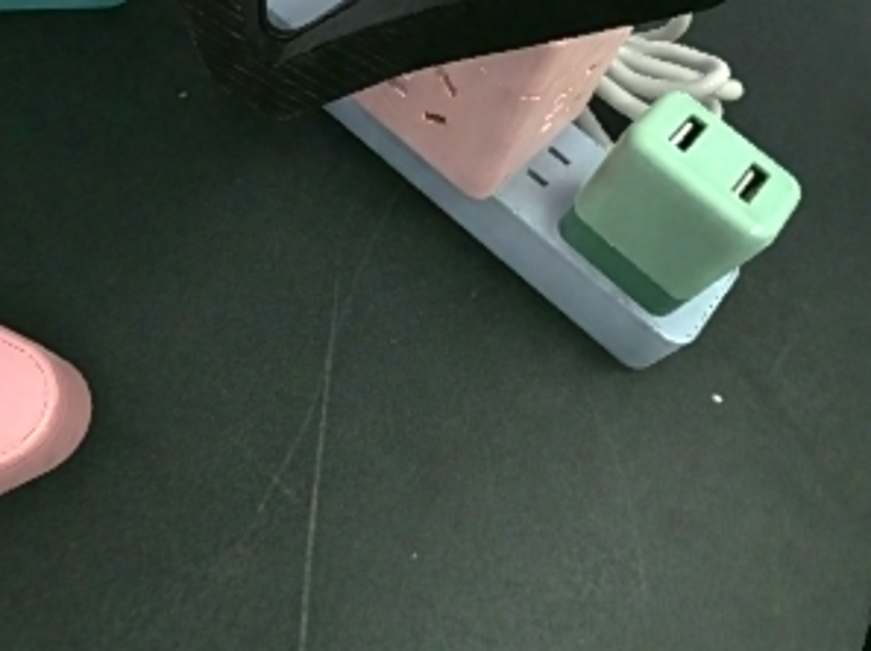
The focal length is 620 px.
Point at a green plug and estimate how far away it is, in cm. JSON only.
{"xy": [711, 180], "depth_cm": 13.9}
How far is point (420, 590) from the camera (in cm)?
15.6
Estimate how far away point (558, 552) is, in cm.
16.7
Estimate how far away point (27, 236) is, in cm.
17.7
